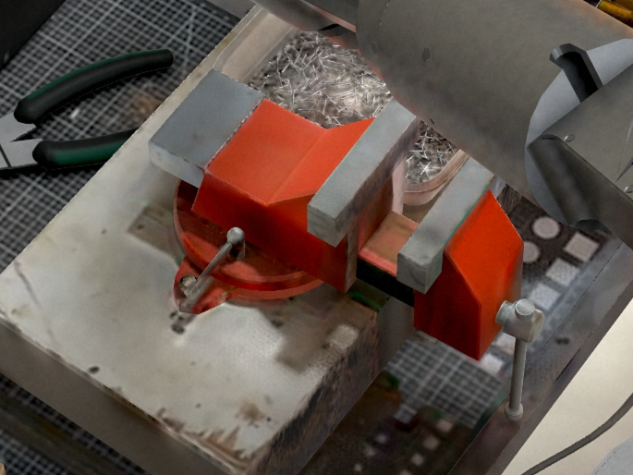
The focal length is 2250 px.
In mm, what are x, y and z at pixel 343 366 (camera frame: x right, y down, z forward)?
(15, 74, 1290)

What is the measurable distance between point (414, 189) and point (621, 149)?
0.54 meters

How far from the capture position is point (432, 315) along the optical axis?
49.15 inches

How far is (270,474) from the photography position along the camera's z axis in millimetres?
1276

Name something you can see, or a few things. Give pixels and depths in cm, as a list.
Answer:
- red bench vise [269,164]: 126.6 cm
- green handled pliers [54,95]: 145.8 cm

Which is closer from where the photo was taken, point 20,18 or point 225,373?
point 225,373

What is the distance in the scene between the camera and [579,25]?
2.651 ft

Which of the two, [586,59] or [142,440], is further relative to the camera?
[142,440]

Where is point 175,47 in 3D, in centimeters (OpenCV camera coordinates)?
(-9.4, -12.7, 149.9)

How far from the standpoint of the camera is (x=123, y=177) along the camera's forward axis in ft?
4.42

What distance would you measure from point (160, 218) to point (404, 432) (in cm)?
19.3

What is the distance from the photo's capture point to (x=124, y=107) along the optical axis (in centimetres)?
147.2

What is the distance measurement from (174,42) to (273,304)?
0.28 m

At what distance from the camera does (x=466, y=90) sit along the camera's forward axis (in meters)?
0.83

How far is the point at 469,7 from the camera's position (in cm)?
84.7

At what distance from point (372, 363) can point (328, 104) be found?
0.529ft

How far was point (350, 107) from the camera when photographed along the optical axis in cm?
136.8

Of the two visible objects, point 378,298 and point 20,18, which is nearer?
point 378,298
